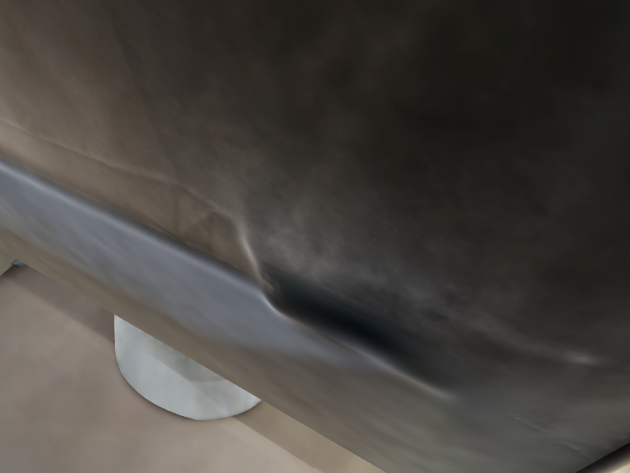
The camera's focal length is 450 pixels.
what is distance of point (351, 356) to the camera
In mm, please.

~407 mm.

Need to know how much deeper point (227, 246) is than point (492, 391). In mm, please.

~70 mm.

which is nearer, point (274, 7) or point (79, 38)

Point (274, 7).

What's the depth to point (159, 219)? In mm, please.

~413 mm.

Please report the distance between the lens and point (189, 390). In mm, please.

~1149 mm.

